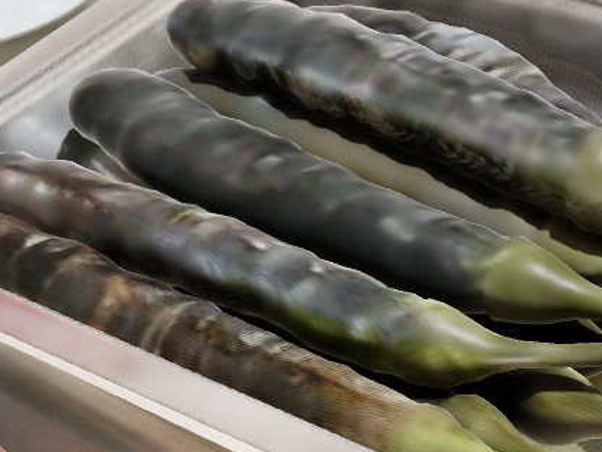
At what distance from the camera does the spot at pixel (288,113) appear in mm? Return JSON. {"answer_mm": 565}
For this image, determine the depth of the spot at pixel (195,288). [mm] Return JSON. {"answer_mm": 504}
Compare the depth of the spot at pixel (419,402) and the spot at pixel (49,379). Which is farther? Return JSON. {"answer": "spot at pixel (49,379)"}
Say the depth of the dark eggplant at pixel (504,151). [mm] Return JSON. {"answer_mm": 501}
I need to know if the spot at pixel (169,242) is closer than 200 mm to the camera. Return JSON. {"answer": false}
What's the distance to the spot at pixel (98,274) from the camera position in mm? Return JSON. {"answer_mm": 516}
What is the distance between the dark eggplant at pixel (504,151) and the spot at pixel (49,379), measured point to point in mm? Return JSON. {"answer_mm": 175}
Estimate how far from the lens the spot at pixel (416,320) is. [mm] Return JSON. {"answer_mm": 457}
